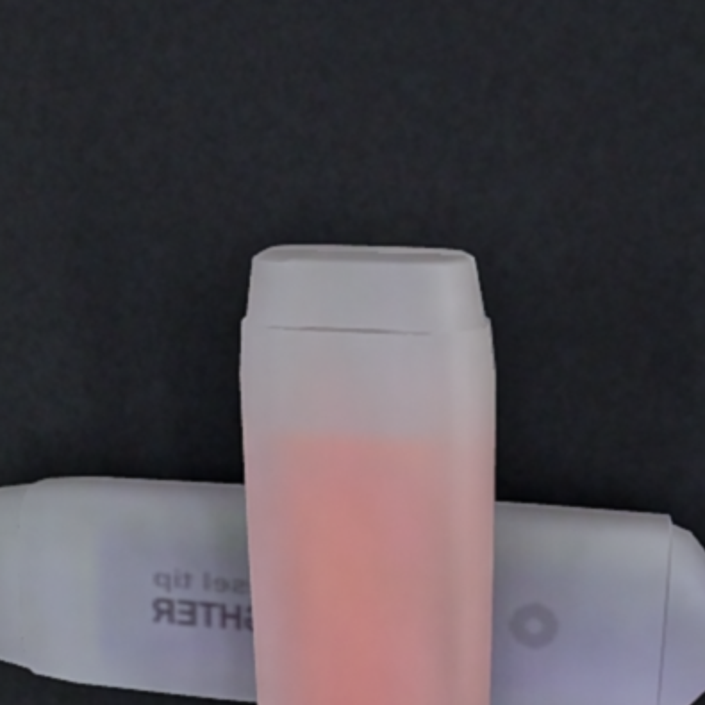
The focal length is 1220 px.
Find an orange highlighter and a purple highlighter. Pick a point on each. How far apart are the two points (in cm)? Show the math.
Orange highlighter: pixel (357, 452), depth ≈ 11.3 cm
Purple highlighter: pixel (586, 646), depth ≈ 13.1 cm
Offset across the image ≈ 3.0 cm
Depth offset = 13.1 − 11.3 = 1.8 cm
Straight-line distance = √(offset across the image² + depth offset²) = √(3.0² + 1.8²) = 3.5 cm
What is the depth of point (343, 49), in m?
0.14
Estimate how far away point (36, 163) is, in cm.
14.5
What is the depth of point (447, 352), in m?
0.11
